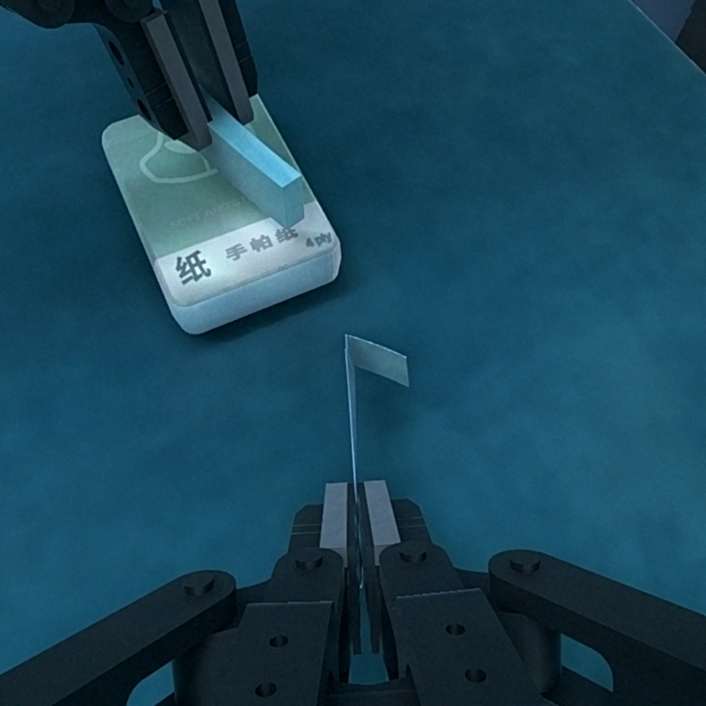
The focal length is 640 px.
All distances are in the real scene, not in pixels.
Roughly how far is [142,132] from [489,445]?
0.150m

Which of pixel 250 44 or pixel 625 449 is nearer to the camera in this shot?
pixel 625 449

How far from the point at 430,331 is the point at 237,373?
0.200 feet

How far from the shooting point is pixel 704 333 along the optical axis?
20.2cm

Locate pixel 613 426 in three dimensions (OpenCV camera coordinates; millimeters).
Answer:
(76, 21, 187)

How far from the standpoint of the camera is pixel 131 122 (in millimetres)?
212

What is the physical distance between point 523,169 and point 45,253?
0.168 metres

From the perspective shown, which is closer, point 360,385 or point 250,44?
point 360,385

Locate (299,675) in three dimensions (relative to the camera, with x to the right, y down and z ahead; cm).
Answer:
(-0.6, 3.8, 7.4)

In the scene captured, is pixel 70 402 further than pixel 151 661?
Yes

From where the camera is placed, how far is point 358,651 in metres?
0.122

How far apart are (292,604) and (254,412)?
10.1 cm

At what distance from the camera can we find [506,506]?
176mm

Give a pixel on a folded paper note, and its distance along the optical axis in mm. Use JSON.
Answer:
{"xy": [386, 364], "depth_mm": 171}

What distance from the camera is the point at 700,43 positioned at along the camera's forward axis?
0.305 meters

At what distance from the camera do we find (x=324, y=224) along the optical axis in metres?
0.195

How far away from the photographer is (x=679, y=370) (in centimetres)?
19.6

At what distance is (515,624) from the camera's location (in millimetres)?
102
